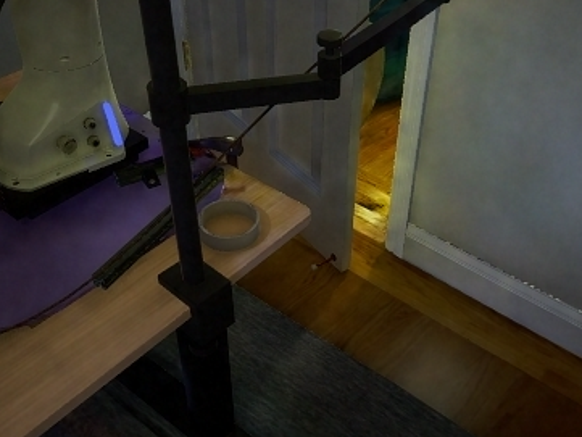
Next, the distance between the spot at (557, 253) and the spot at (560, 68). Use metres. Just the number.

0.48

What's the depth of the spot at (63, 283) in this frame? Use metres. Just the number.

0.91

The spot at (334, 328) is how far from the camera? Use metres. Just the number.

1.83

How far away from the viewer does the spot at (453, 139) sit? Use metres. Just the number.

1.70

